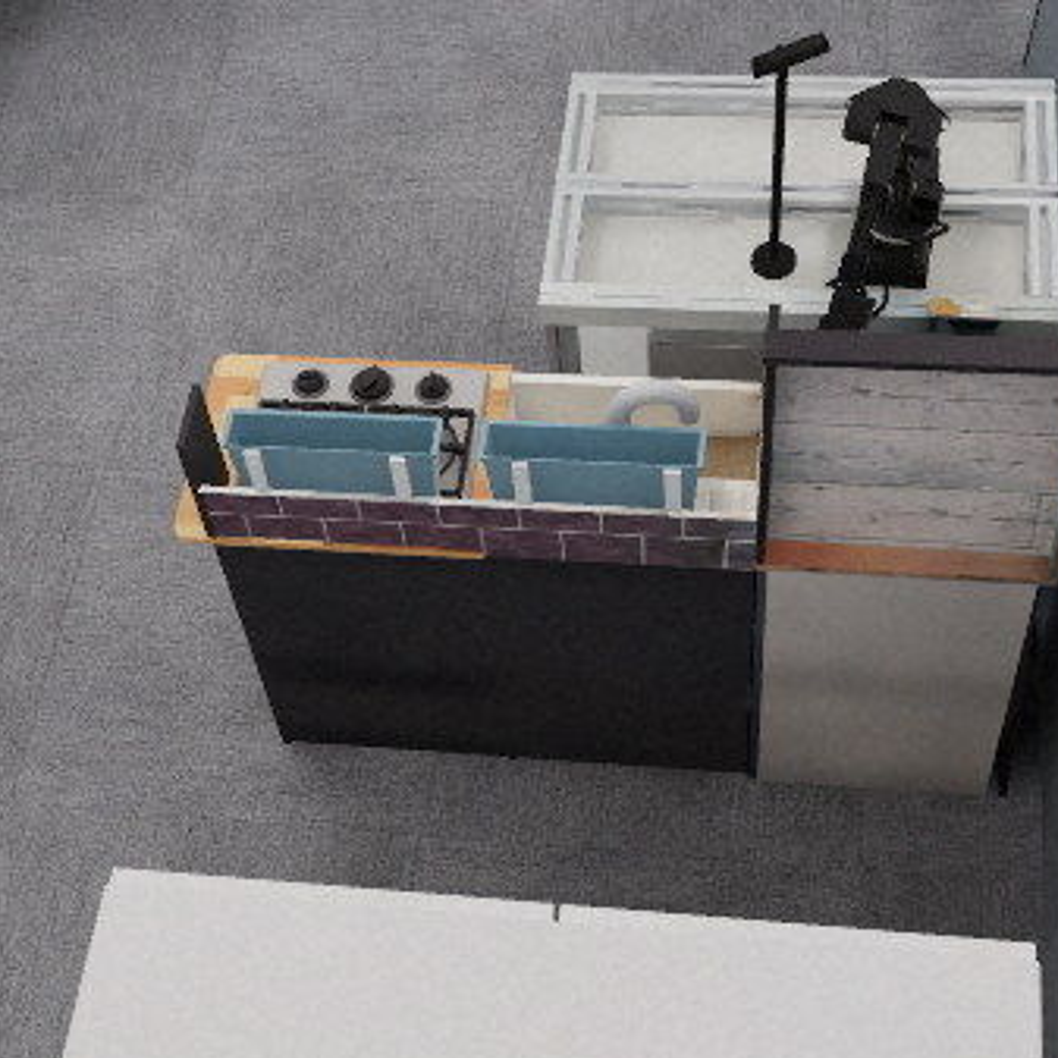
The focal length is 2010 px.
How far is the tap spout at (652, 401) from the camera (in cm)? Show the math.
True span ≈ 9.7 cm
Edges: (612, 400), (699, 404)
Span in the image = √((699 - 612)² + (404 - 400)²) = 87 px
Depth = focal length · true span / span in the image = 2010 · 9.7 / 87 = 224.1 cm
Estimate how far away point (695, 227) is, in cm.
271.3
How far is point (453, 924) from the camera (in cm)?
193.6
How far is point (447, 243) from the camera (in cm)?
340.7
